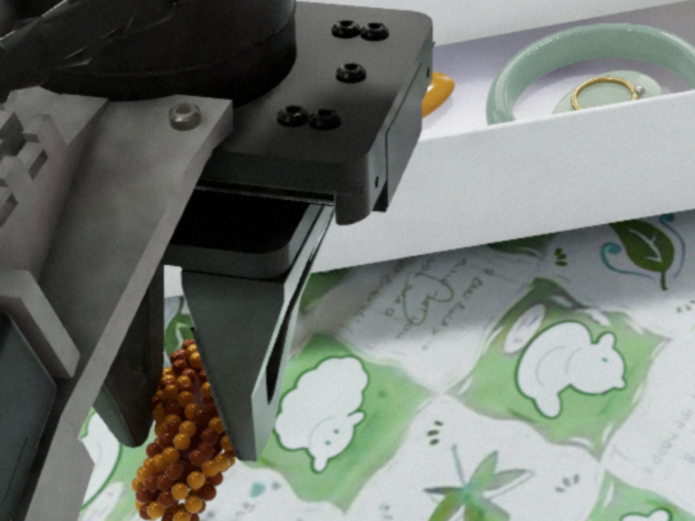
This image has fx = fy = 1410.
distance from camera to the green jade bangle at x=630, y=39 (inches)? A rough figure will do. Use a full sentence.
Measured from the camera, the green jade bangle at x=630, y=39 is 17 in away.
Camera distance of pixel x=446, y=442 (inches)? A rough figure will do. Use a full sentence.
By my estimate, pixel x=446, y=442 is 14 in from the camera.
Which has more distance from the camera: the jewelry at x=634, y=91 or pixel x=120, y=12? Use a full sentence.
Comparing how far pixel x=120, y=12 and the jewelry at x=634, y=91 are from the camera, the farther is the jewelry at x=634, y=91.
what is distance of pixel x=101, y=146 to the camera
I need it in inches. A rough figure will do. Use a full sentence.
In camera coordinates, pixel x=101, y=146 has a depth of 10 in.
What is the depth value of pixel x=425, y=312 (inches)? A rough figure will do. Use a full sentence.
The distance between the lens and pixel x=425, y=312 is 16 in.
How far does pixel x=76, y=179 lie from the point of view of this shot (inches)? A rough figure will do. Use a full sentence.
Looking through the camera, pixel x=76, y=179 is about 10 in away.
